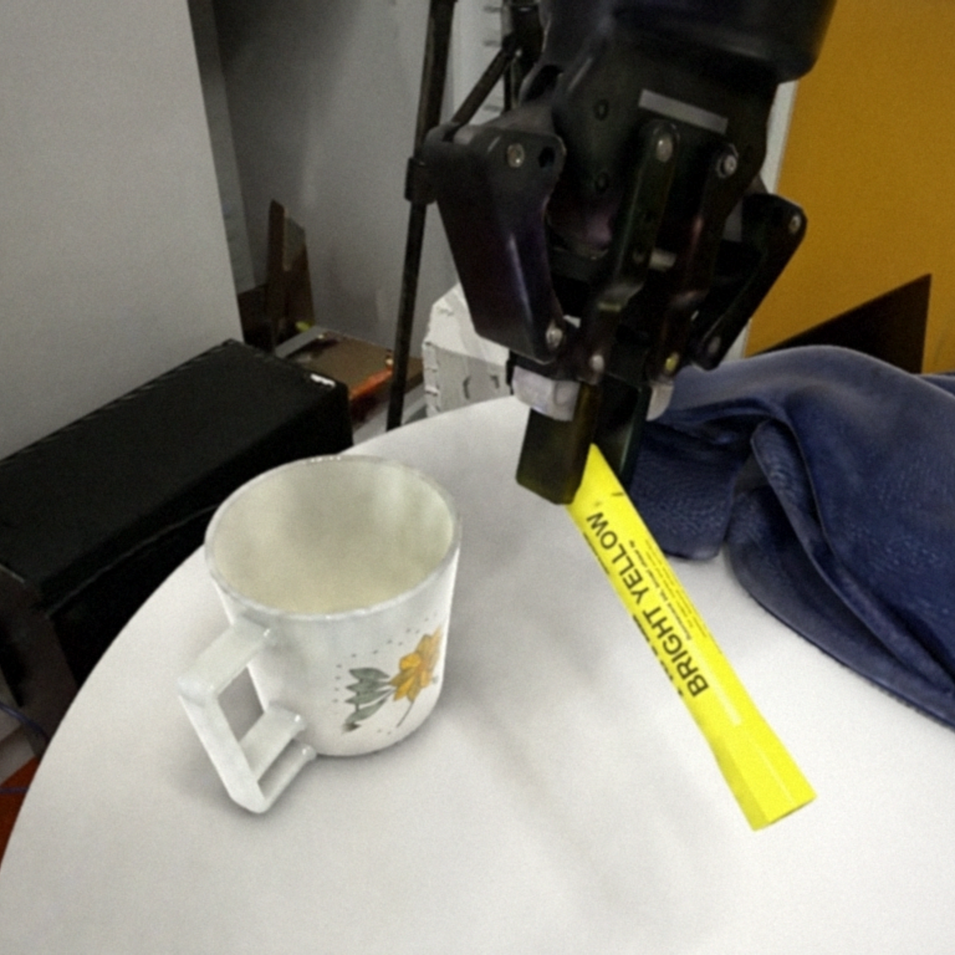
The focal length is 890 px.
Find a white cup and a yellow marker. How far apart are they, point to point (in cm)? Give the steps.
White cup: pixel (362, 585), depth ≈ 40.1 cm
Yellow marker: pixel (648, 572), depth ≈ 24.8 cm
Gap across the image ≈ 10.4 cm
Depth gap = 40.1 - 24.8 = 15.3 cm
Distance = √(gap across the image² + depth gap²) = √(10.4² + 15.3²) = 18.5 cm
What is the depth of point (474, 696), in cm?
38.3
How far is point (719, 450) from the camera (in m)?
0.483
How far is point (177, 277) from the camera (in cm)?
113.9
